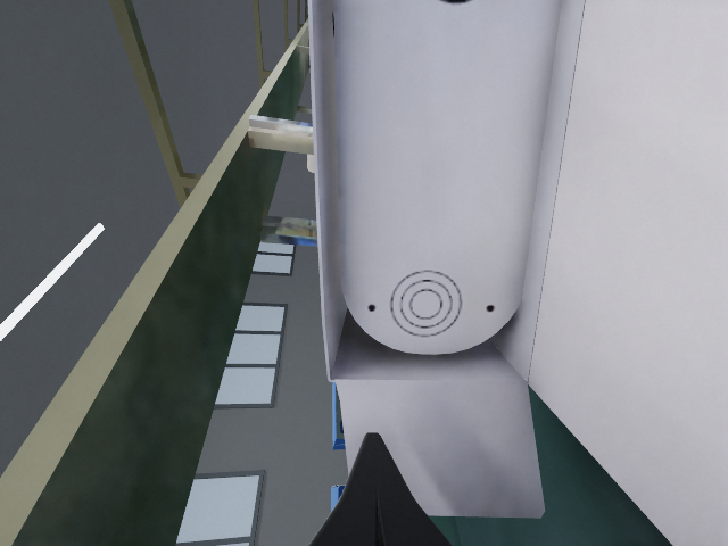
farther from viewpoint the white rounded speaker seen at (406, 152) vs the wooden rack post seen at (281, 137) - the wooden rack post
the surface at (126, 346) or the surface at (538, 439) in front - the surface at (538, 439)
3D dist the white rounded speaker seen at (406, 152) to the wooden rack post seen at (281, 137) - 66 cm
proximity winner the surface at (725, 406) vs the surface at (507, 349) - the surface at (725, 406)
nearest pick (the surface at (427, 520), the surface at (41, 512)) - the surface at (427, 520)
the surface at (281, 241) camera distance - 88 cm
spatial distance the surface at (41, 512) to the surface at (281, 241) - 74 cm
